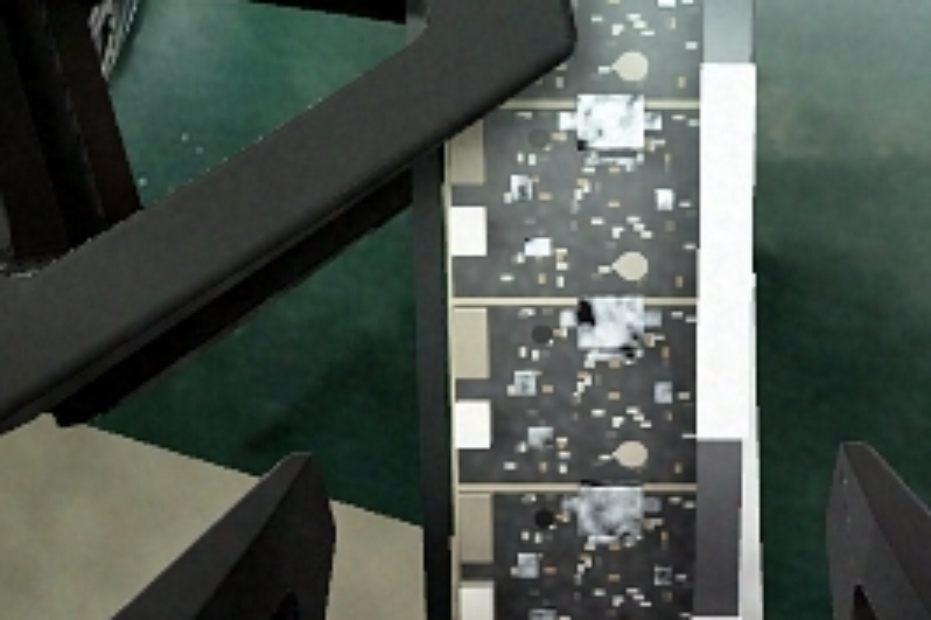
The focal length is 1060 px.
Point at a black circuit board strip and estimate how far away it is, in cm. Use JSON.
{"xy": [596, 551], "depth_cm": 12.8}
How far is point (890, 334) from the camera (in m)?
0.265
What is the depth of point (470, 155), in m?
0.119
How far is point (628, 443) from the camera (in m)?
0.126
